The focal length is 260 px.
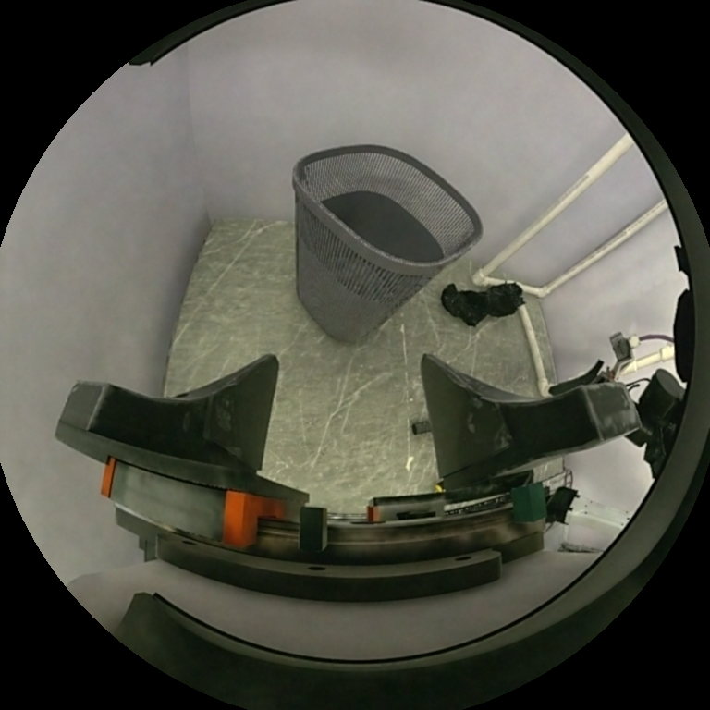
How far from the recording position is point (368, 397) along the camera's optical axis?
0.508 metres

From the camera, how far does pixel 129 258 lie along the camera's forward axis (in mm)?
284

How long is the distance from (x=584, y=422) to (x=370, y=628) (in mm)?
49

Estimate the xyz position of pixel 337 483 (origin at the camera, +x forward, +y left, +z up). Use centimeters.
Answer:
(44.0, 3.2, -24.1)

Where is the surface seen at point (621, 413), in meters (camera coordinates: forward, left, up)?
(0.031, -0.056, -0.012)

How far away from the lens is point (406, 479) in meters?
0.473

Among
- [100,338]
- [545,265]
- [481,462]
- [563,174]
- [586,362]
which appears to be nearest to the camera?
[481,462]

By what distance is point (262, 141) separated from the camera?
1.228 feet

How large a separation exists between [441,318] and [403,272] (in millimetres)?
396

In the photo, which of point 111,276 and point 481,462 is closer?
point 481,462

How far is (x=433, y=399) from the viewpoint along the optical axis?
0.424 feet

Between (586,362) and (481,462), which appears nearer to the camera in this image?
(481,462)

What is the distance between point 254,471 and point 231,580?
10.7cm

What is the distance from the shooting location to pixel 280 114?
318mm

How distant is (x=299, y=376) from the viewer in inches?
19.15

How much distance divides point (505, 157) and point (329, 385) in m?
0.635

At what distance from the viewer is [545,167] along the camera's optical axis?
0.361 m

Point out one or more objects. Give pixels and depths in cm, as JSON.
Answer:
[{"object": "mesh trash bin", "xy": [364, 245], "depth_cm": 24.3}, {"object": "black bag", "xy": [471, 305], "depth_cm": 63.5}]
